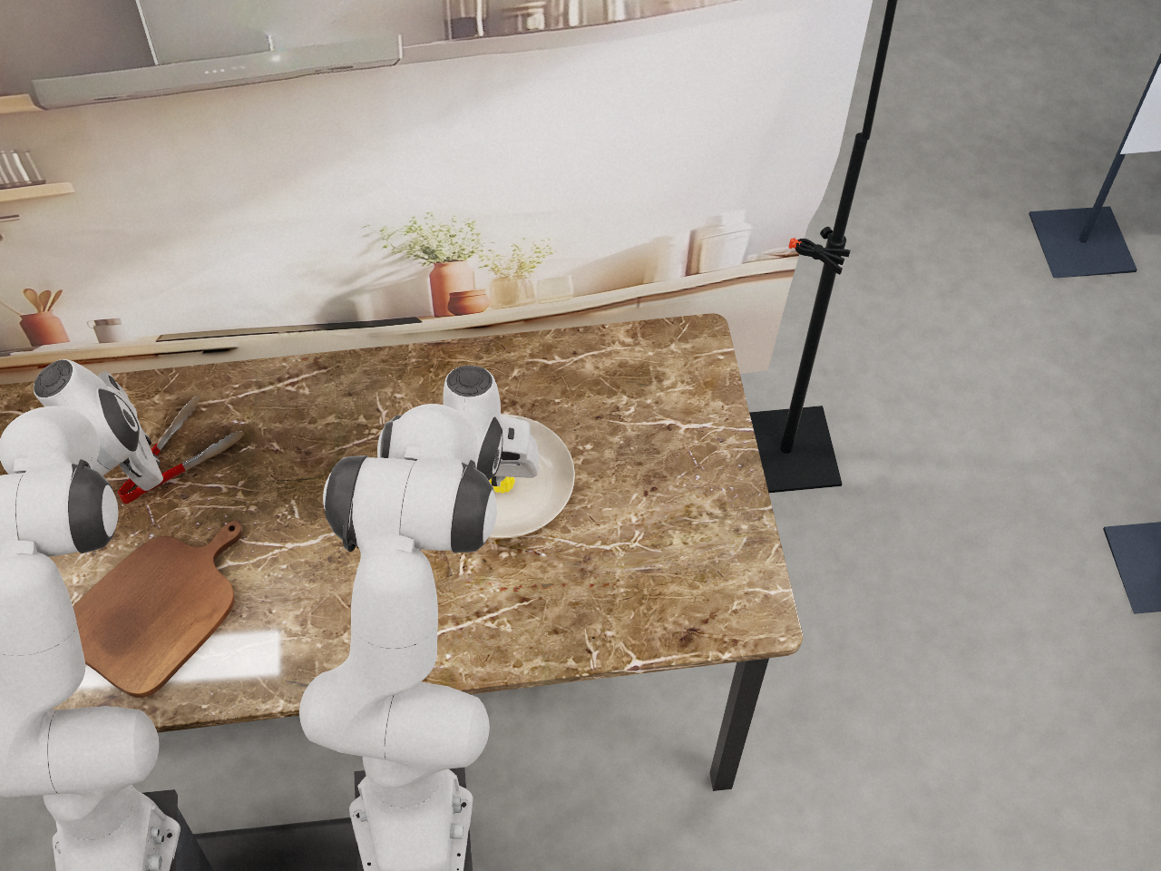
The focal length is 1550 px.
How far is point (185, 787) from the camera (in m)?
3.174
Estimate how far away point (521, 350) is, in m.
2.880
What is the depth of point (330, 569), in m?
2.622
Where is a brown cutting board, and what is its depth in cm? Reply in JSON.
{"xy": [142, 607], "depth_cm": 255.6}
